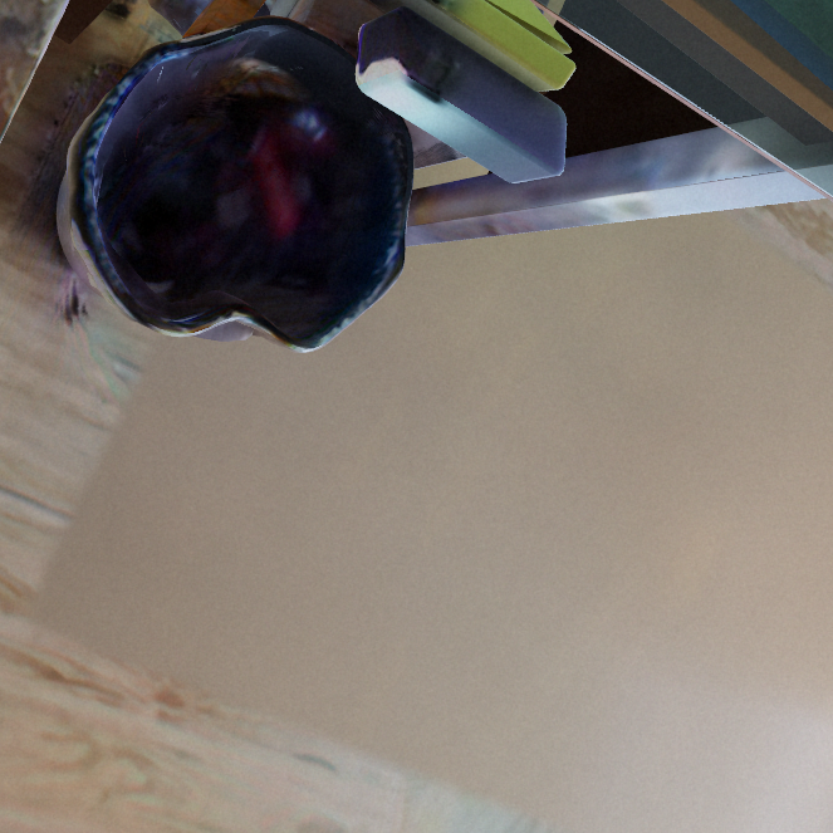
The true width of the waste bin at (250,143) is 27.7 cm.
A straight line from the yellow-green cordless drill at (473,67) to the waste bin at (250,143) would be 62.7 cm long.
